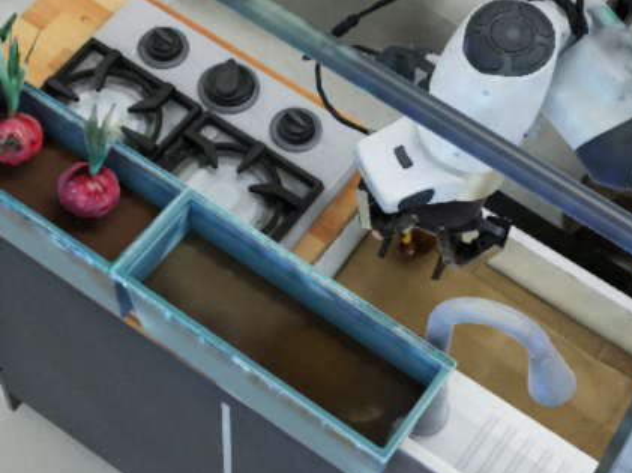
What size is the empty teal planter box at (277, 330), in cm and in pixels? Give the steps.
Real size ≈ 26.3 cm
Opposite edges: (141, 235), (414, 426)
Size in pixels = √((414 - 141)² + (426 - 235)²) = 333 px
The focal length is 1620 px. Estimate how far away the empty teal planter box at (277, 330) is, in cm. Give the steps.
Depth = focal length × real size / size in pixels = 1620 × 26.3 / 333 = 127.9 cm
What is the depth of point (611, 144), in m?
1.243
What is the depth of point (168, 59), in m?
1.568
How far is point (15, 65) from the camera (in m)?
1.329
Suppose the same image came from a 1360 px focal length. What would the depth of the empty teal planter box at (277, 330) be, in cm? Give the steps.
Depth = focal length × real size / size in pixels = 1360 × 26.3 / 333 = 107.4 cm
